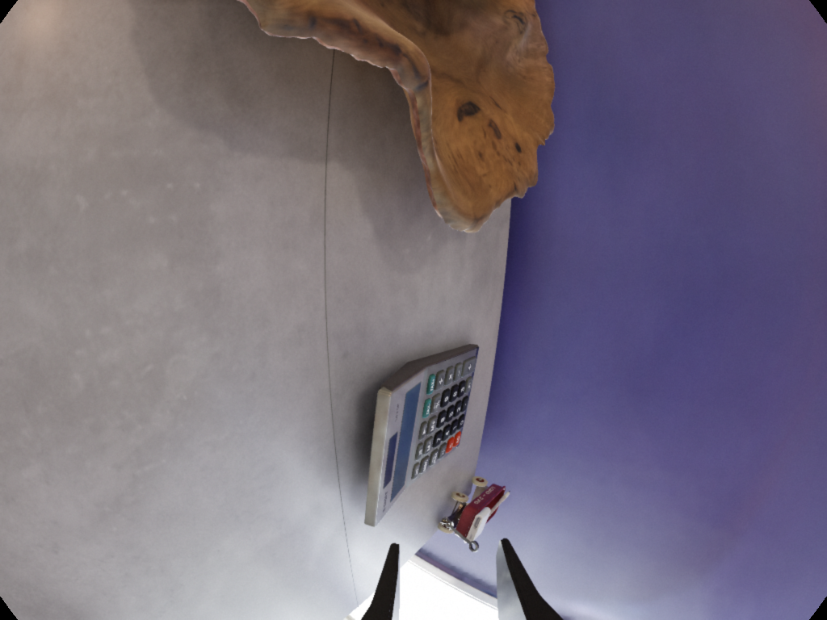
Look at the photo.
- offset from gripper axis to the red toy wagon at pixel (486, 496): 73 millimeters to the right, 181 millimeters down
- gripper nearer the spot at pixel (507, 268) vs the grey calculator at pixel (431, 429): the grey calculator
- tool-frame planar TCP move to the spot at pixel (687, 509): 321 millimeters to the right, 187 millimeters down
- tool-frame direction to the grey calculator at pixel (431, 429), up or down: down
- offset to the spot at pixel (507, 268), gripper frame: 91 millimeters to the right, 78 millimeters up, 288 millimeters forward
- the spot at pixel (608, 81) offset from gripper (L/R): 177 millimeters to the right
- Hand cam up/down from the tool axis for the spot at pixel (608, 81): up
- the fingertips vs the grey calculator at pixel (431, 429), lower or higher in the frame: lower
